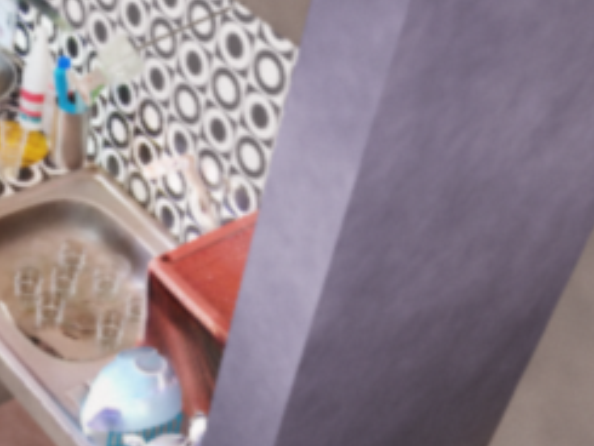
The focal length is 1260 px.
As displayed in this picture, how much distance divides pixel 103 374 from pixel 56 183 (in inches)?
26.60

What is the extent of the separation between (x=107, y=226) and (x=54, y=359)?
17.83 inches

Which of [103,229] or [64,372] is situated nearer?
[64,372]

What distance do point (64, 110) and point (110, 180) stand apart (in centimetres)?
19.7

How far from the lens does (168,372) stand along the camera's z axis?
2.28m

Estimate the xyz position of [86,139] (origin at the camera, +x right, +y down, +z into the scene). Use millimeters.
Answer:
(-475, -189, 2825)

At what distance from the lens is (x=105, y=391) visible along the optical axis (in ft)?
7.36

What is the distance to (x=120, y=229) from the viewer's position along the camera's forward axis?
2.76 m

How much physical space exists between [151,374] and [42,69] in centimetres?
91.3

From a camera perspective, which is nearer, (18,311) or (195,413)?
(195,413)

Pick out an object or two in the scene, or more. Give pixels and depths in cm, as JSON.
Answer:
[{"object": "steel utensil cup", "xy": [61, 149], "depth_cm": 281.8}]

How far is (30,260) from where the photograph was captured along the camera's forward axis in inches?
106.70

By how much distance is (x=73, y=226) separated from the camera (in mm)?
2809

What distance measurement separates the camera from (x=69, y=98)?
2.83 m

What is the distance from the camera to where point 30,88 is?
2.86 m

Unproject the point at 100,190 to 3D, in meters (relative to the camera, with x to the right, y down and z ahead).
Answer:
(-0.443, -0.074, 2.827)

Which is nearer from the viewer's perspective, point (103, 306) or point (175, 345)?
point (175, 345)

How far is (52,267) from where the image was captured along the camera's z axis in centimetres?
270.7
